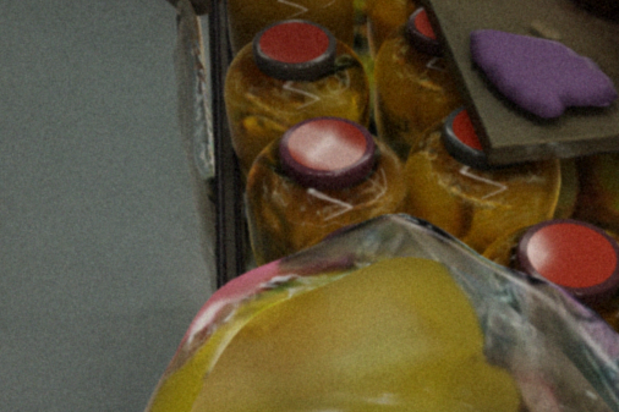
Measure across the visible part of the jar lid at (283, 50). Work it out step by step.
Actual span ≈ 7.2 cm
Edges: (252, 50), (336, 50)
Span in pixels = 336 - 252 = 84 px
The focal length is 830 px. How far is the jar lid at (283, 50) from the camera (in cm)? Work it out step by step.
Depth = focal length × actual span / span in pixels = 830 × 7.2 / 84 = 71.1 cm
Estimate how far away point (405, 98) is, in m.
0.736
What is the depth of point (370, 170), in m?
0.628
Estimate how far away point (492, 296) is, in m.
0.301
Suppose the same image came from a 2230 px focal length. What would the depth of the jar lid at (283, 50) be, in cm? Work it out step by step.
Depth = focal length × actual span / span in pixels = 2230 × 7.2 / 84 = 191.1 cm
